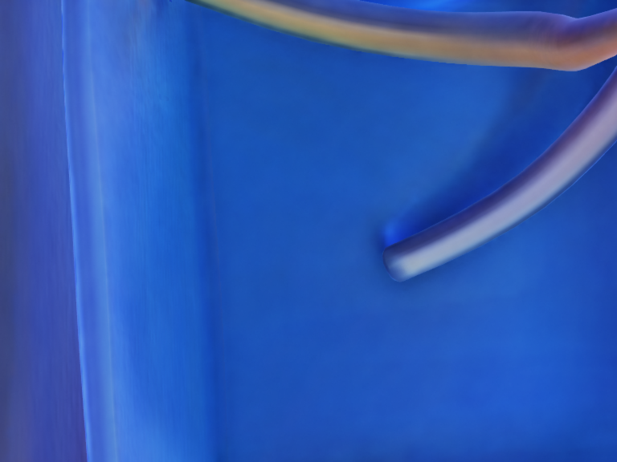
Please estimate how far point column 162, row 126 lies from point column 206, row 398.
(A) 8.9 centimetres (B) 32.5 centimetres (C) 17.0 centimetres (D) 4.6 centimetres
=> C
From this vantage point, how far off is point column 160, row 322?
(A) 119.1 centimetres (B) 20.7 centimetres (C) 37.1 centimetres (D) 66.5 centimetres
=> D
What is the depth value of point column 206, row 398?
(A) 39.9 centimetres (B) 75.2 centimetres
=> B
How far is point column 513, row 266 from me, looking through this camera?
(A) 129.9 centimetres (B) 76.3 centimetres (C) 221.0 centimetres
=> B
